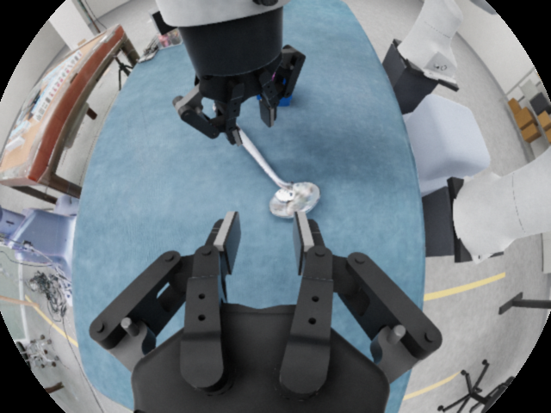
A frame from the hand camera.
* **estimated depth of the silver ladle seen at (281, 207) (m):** 0.29
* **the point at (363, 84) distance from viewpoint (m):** 0.37
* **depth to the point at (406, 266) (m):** 0.28
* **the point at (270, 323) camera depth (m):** 0.06
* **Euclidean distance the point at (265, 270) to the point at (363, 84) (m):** 0.43
